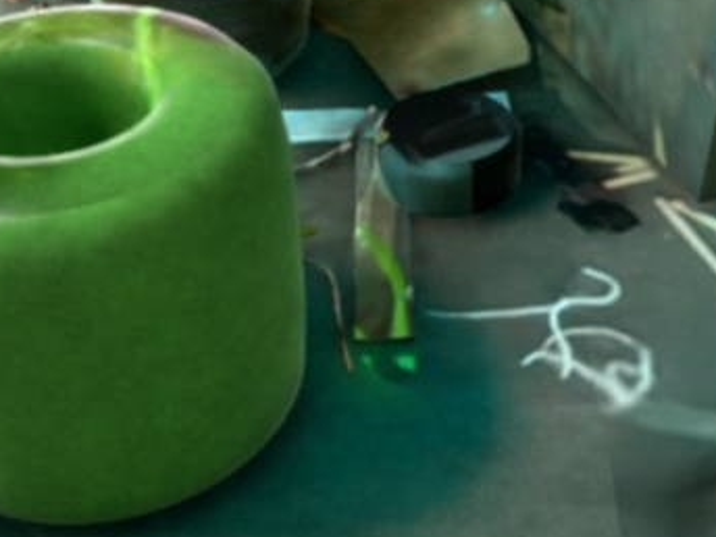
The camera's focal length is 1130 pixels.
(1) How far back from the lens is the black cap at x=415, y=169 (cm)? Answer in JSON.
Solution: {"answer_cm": 39.2}
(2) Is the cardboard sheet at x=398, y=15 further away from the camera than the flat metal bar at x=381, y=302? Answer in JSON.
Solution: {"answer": true}
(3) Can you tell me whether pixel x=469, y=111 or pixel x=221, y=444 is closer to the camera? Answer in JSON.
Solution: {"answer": "pixel x=221, y=444"}
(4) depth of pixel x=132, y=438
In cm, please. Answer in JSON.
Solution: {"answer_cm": 28.5}
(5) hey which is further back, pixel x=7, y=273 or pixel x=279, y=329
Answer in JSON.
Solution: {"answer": "pixel x=279, y=329"}
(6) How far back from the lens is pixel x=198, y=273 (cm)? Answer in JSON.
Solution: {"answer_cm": 26.4}
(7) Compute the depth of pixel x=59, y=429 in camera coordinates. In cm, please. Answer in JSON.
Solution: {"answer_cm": 27.8}
